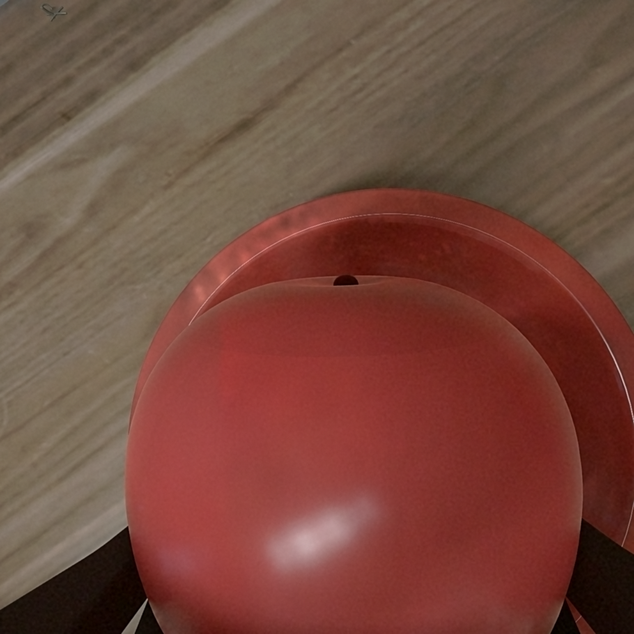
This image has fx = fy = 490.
Query: Where along the depth axis is pixel (x=55, y=511), counting from the camera, in millimeters? Return JSON.
Result: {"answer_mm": 211}
Query: Which of these is closer to the viewer: pixel (x=218, y=14) or pixel (x=605, y=296)? Return JSON.
Result: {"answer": "pixel (x=605, y=296)"}
Query: Which one's nearer, pixel (x=616, y=141) or pixel (x=626, y=433)? Return JSON.
Result: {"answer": "pixel (x=626, y=433)"}
Query: Where along the depth axis is pixel (x=48, y=186), counting from the camera, in millimeters? Return JSON.
Result: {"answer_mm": 217}
Query: What's the distance from my viewpoint to pixel (x=348, y=159), in millimeters? Return JSON.
Result: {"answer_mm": 210}
Query: Measure the straight-line distance from pixel (x=348, y=159) to pixel (x=626, y=433). (in millimeters) Return JSON.
Result: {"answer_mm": 144}
Query: Distance, pixel (x=55, y=511) to pixel (x=605, y=296), in millimeters? Return JSON.
Result: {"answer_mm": 228}
